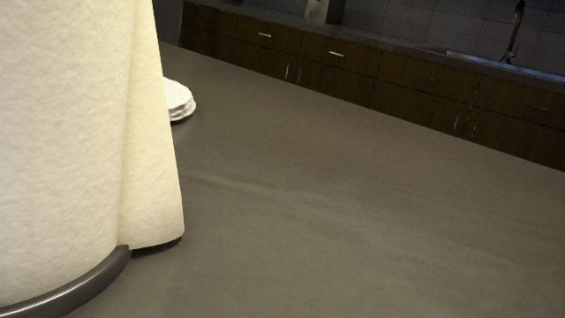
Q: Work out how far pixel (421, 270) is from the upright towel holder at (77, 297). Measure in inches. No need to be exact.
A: 8in
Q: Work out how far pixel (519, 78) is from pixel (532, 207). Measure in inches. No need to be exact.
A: 69in
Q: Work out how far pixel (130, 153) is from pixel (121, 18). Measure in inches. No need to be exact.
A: 3in
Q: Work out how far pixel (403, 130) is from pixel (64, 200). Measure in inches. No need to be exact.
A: 21in
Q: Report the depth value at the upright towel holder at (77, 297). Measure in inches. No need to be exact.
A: 8in
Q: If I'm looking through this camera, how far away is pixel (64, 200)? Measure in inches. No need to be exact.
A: 7in
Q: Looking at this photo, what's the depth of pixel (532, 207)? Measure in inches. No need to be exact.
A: 18in
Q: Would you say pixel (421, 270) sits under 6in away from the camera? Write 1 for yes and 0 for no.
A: 0
